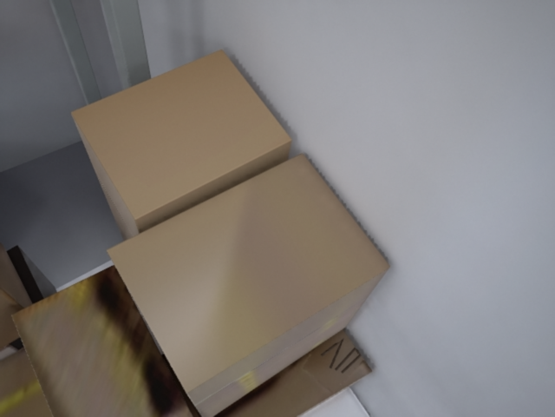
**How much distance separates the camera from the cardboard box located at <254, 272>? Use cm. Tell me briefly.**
Roughly 65.0 centimeters.

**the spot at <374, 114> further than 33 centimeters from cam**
yep

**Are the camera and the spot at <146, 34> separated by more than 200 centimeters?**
nope

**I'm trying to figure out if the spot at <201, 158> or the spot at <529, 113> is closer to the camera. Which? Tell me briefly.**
It looks like the spot at <529, 113> is nearer.

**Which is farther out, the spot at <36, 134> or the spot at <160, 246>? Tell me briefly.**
That's the spot at <36, 134>.

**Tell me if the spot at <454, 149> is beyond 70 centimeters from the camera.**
nope

